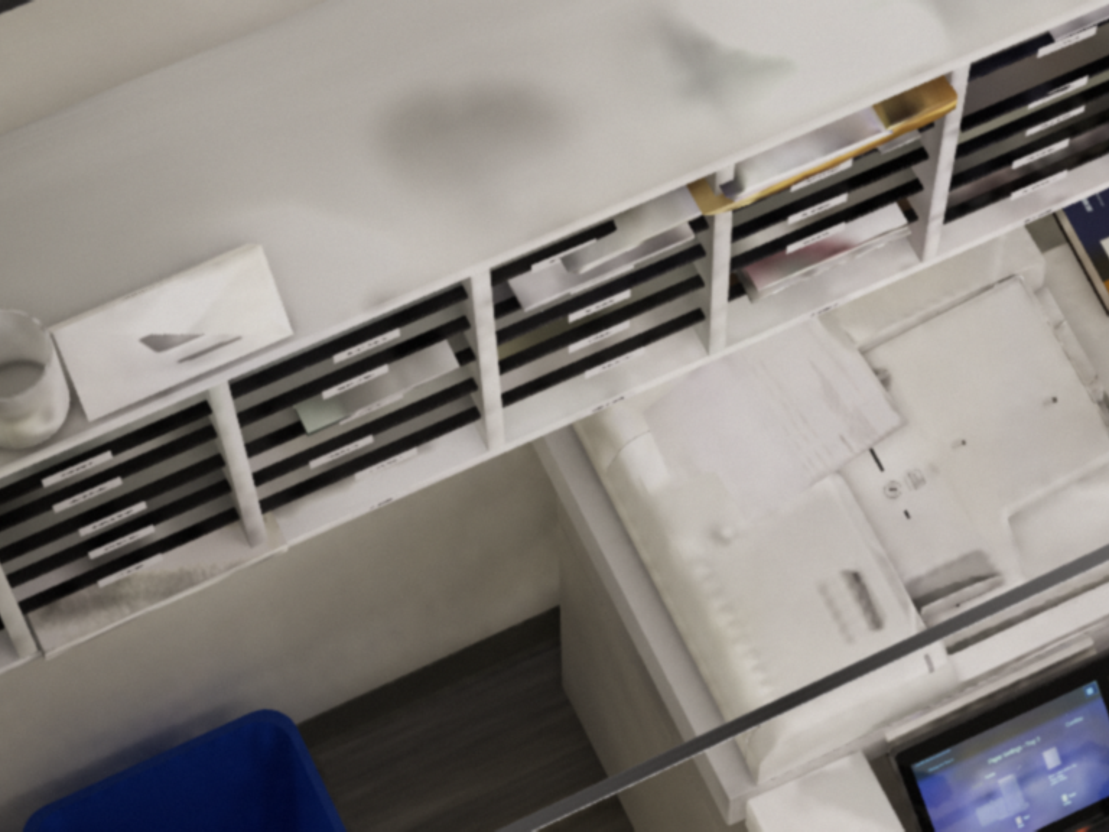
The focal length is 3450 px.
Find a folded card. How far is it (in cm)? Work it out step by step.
Position in the image: (221, 308)
Opposite edges: (69, 374), (275, 287)
Span in pixels = √((275 − 69)² + (374 − 287)²) = 224 px
Physical span ≈ 19.1 cm
Depth = focal length × physical span ÷ span in pixels = 3450 × 19.1 ÷ 224 = 294.2 cm
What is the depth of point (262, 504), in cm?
331.6
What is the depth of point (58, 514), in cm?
316.9
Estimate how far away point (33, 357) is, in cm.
299.4
